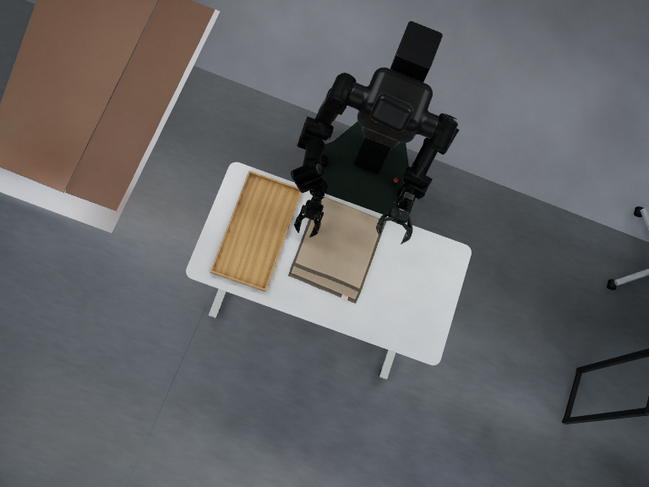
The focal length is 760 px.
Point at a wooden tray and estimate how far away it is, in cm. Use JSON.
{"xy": [243, 259], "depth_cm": 337.8}
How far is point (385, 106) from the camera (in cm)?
293.7
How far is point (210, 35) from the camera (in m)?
4.556
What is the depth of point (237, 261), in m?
3.372
